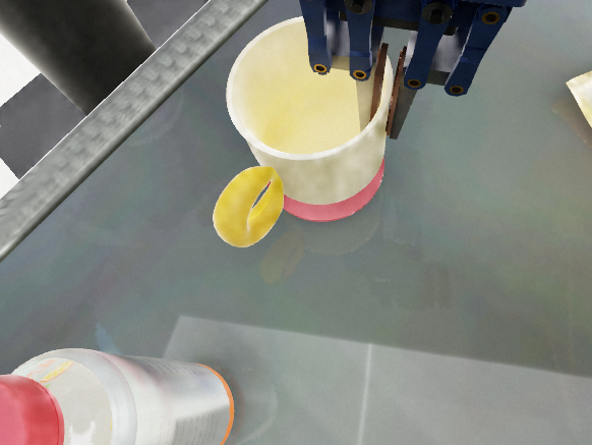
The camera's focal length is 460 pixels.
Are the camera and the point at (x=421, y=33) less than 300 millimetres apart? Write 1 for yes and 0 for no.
1
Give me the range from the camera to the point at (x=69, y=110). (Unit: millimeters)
About 848 millimetres.
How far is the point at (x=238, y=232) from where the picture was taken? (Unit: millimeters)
About 254 millimetres.
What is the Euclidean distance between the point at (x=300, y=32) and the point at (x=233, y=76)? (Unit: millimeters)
About 50 millimetres.
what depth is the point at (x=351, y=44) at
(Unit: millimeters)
About 189 millimetres.
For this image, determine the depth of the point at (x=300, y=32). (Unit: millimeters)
About 270 millimetres.
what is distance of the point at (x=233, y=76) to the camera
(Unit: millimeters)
About 259 millimetres.
